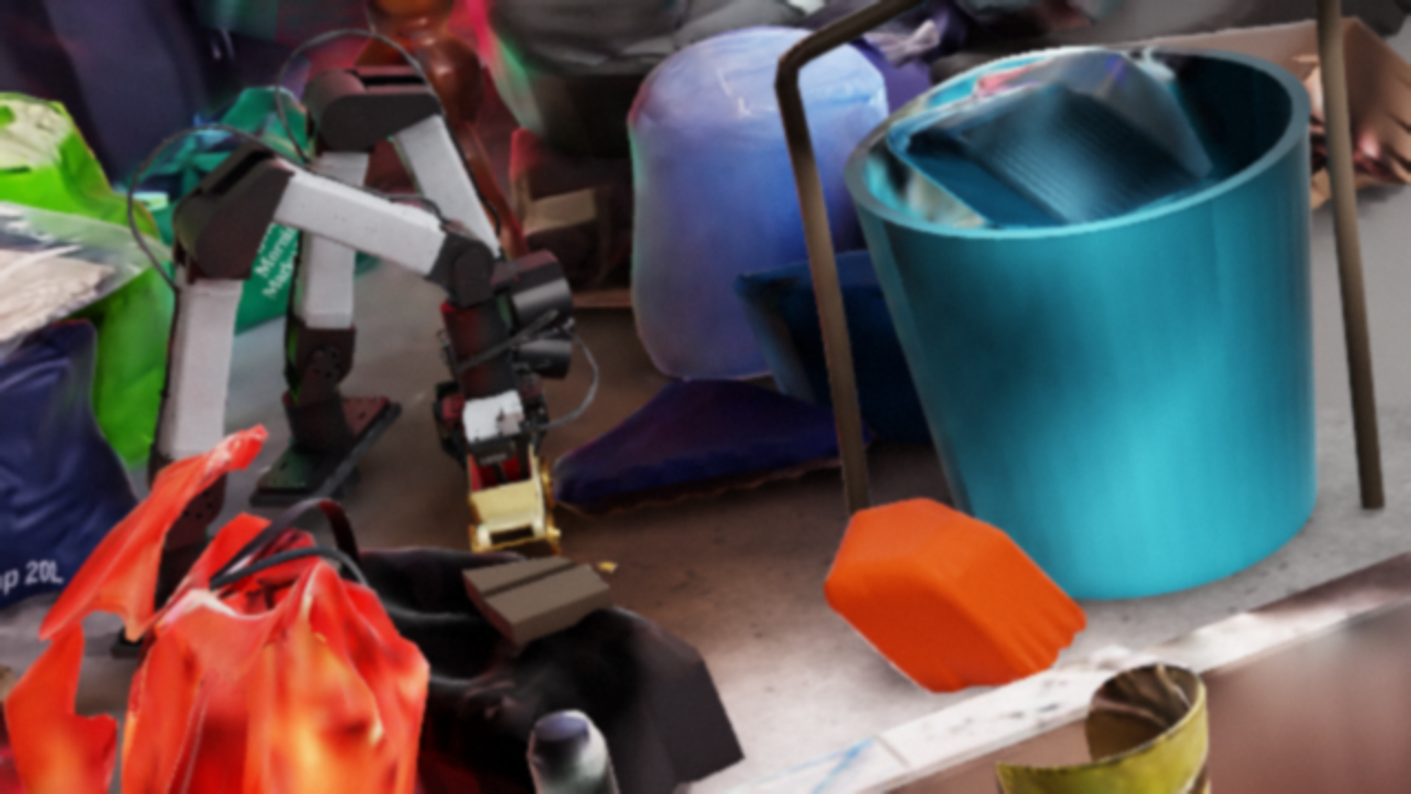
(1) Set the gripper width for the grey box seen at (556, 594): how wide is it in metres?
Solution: 0.1
